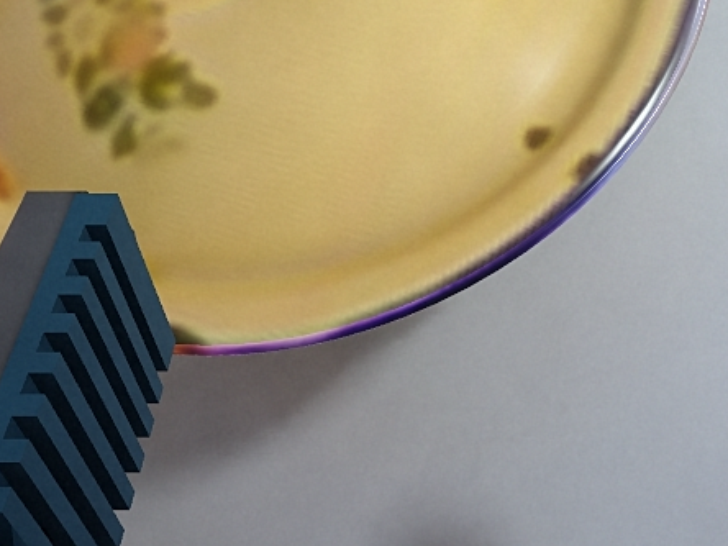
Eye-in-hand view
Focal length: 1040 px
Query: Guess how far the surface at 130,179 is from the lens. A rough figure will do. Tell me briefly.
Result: The distance from the camera to the surface at 130,179 is 18 cm.
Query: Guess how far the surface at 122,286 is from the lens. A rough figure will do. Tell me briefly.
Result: The distance from the camera to the surface at 122,286 is 11 cm.
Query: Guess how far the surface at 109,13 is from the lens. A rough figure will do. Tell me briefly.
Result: The distance from the camera to the surface at 109,13 is 18 cm.
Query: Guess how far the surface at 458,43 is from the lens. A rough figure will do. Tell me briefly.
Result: The distance from the camera to the surface at 458,43 is 17 cm.
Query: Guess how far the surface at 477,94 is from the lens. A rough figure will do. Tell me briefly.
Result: The distance from the camera to the surface at 477,94 is 16 cm.
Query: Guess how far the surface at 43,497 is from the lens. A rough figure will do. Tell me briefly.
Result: The distance from the camera to the surface at 43,497 is 9 cm.
